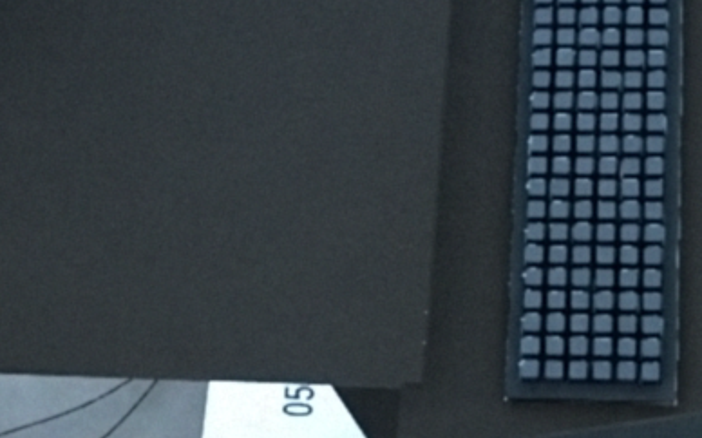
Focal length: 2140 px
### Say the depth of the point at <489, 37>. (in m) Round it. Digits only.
1.8

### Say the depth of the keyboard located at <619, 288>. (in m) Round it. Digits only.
1.7

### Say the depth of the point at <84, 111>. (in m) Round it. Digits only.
1.8

